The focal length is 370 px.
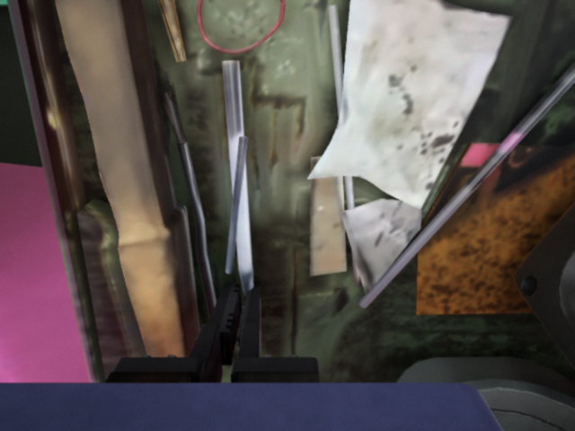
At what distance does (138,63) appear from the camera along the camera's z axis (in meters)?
0.129

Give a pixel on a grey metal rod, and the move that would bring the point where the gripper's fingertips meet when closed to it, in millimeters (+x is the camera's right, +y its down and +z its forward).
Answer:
[233, 94], offset (1, -85, -38)

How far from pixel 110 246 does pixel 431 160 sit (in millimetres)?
140

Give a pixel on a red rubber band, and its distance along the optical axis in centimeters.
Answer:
(270, 31), 13.9 centimeters

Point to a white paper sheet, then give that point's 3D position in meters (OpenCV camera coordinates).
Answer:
(413,134), at (0.051, -0.033, 0.152)

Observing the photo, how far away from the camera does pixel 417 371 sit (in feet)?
0.660

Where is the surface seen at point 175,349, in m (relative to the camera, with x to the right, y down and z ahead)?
(-0.051, 0.062, 0.172)

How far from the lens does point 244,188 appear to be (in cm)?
15.5

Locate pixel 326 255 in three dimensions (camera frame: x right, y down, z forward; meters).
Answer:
(0.019, 0.019, 0.181)

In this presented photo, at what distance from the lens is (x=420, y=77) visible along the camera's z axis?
0.142 meters

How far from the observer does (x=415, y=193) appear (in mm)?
165

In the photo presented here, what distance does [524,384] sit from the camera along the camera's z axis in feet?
0.595

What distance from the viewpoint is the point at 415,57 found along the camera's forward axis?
0.139 metres

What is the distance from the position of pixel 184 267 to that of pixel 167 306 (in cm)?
1.8

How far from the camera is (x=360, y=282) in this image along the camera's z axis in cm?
18.7

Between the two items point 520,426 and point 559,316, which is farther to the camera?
point 520,426

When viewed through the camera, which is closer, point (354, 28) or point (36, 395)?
point (36, 395)

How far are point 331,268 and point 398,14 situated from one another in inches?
4.38

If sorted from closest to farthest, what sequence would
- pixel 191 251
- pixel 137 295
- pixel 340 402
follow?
pixel 340 402
pixel 137 295
pixel 191 251

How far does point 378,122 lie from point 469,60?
39 millimetres

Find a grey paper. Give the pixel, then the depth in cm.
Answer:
(375, 233), 17.4 cm
